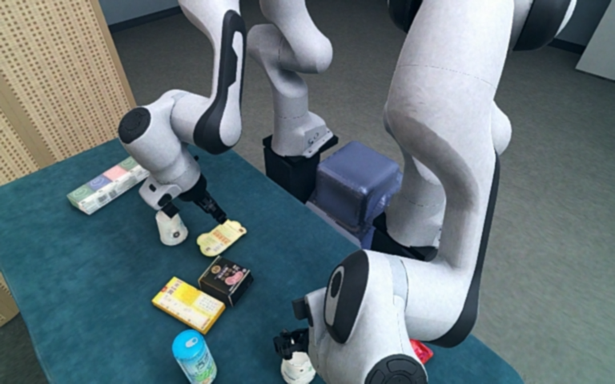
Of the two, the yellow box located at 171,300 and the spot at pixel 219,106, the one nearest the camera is the spot at pixel 219,106.
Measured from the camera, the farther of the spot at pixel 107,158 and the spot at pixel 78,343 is the spot at pixel 107,158.
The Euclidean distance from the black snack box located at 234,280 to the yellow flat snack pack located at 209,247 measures 148 mm.
